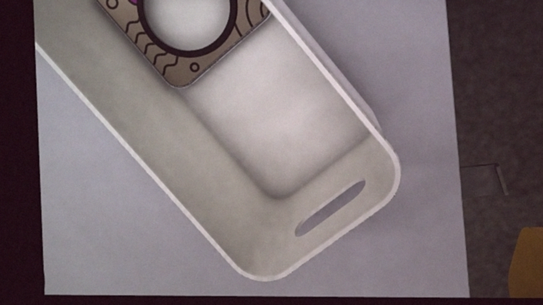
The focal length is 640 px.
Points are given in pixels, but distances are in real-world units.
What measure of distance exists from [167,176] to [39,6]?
0.103m

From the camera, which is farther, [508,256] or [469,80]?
[508,256]

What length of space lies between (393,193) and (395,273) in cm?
12.7

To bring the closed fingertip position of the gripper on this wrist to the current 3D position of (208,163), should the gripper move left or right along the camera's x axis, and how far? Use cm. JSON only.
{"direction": "left", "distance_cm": 3.5}

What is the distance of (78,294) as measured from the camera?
16.74 inches

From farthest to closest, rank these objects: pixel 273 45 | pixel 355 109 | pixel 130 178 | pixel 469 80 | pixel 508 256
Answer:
pixel 508 256
pixel 469 80
pixel 130 178
pixel 273 45
pixel 355 109

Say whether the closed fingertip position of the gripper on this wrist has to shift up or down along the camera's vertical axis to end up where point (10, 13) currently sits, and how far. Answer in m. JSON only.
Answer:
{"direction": "up", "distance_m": 0.020}

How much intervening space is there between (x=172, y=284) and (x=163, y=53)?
15.3 cm

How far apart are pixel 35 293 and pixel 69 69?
0.288m

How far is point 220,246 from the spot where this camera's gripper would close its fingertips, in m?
0.194

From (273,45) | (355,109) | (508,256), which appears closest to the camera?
(355,109)

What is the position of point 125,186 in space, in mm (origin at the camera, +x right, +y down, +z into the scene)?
(-92, 22, 400)

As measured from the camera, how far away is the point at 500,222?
1.029 m

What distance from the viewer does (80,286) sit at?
0.423 meters

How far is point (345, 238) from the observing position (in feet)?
1.284

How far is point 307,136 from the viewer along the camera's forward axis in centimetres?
37.3

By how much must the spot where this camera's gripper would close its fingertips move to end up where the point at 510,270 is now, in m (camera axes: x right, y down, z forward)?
(0.042, 0.005, 0.003)

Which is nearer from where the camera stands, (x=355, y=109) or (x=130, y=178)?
(x=355, y=109)

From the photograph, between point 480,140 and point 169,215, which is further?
point 480,140

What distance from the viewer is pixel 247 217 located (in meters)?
0.344

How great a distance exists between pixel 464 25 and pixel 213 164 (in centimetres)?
70.6

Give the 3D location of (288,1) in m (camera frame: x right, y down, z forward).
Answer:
(0.009, -0.085, 0.357)

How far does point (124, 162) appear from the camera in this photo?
1.297 ft

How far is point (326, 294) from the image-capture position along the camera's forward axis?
0.403 meters

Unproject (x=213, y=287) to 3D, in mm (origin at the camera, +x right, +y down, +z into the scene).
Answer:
(-37, 88, 412)

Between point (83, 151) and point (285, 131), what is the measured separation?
0.421ft

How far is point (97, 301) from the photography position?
0.020 meters
